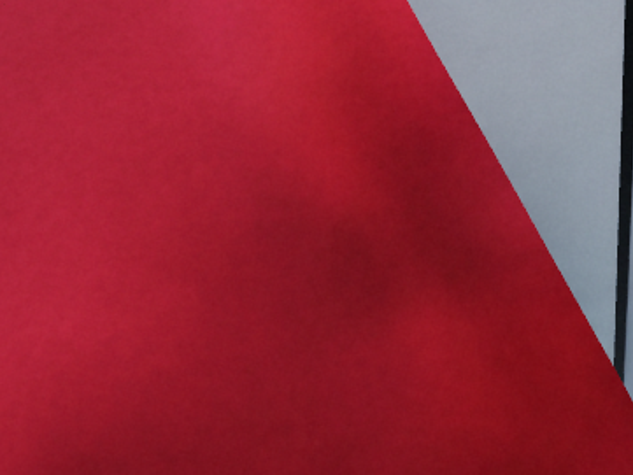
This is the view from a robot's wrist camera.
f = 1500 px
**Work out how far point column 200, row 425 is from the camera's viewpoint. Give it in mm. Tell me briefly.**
The depth is 162 mm.

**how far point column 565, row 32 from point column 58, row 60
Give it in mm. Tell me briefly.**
That's roughly 148 mm.

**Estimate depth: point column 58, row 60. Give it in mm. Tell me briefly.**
189 mm from the camera.

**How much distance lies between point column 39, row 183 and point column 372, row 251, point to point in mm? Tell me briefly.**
Somewhere around 42 mm.

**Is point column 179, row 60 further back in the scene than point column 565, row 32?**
no

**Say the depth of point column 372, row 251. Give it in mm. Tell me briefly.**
Approximately 168 mm.

